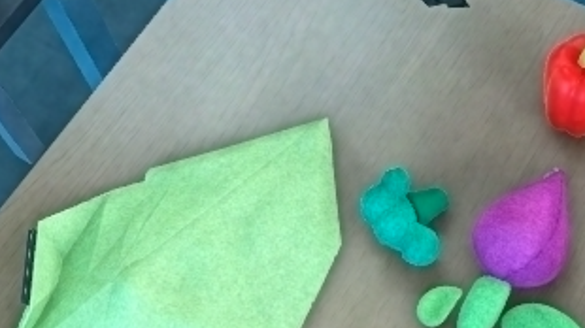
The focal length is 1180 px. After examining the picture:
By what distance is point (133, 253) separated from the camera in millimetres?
701

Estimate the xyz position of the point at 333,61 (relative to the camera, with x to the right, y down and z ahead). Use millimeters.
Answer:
(27, -68, 778)

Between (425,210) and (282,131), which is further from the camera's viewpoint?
(282,131)

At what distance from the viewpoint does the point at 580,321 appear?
679 mm

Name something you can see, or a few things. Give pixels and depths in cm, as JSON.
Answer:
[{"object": "purple plush turnip", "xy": [506, 253], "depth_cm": 66.1}, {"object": "green broccoli toy", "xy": [384, 210], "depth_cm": 68.9}]

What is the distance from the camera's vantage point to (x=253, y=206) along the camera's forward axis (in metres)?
0.72

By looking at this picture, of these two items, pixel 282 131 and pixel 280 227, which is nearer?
pixel 280 227

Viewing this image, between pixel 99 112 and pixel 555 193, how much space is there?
0.30 meters

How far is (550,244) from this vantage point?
658 mm

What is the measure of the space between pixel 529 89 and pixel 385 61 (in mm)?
95

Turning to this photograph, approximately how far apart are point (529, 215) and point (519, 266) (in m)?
0.03

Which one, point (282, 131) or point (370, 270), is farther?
point (282, 131)

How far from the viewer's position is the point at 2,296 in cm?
73.5

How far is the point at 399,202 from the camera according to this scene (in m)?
0.69

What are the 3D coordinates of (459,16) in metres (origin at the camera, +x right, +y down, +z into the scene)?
(0.111, -0.098, 0.780)

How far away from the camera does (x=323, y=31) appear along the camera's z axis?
0.79 metres

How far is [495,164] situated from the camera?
0.73m
